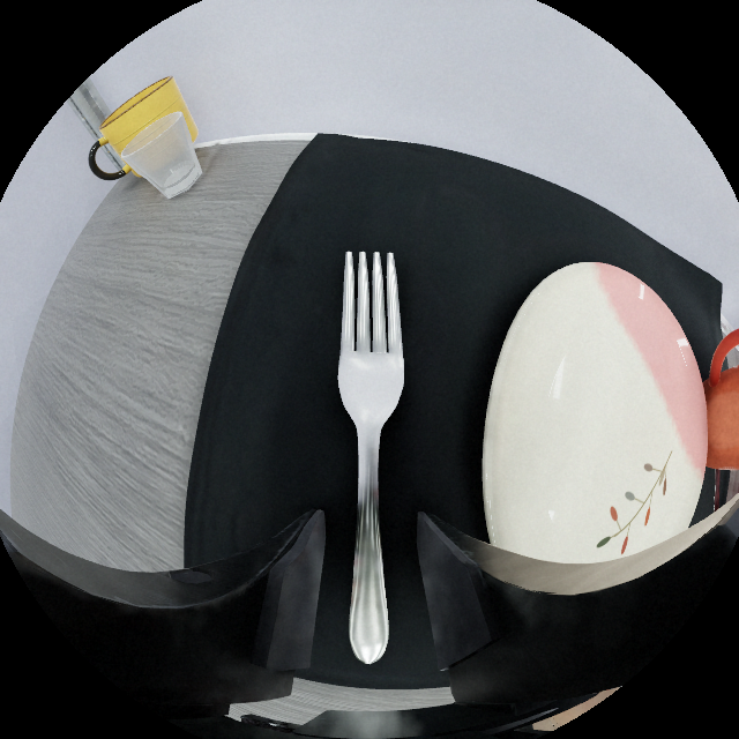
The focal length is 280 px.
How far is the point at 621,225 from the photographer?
0.149 meters

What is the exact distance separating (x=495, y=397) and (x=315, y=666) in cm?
16.7

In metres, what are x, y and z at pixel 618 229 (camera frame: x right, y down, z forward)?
(0.210, -0.118, 0.147)

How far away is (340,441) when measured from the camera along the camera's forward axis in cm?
11.5

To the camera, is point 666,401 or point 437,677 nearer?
point 437,677

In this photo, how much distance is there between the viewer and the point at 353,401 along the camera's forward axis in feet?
0.360

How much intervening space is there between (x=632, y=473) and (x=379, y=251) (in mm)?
191

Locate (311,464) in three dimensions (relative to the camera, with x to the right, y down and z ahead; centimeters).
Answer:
(-2.5, 4.1, 11.3)

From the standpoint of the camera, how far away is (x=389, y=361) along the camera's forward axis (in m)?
0.120

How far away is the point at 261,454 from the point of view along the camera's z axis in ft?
0.371

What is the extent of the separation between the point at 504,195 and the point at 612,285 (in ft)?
0.304

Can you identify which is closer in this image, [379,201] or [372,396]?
[372,396]

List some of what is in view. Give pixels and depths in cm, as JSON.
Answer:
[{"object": "silver fork", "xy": [365, 368], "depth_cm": 11.9}, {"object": "translucent small cup", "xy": [166, 136], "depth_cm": 10.6}]

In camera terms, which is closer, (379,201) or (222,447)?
(222,447)

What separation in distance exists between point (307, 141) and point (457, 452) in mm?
244

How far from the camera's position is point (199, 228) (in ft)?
0.492

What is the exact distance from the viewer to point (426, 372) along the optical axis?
122mm

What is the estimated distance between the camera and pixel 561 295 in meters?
0.118
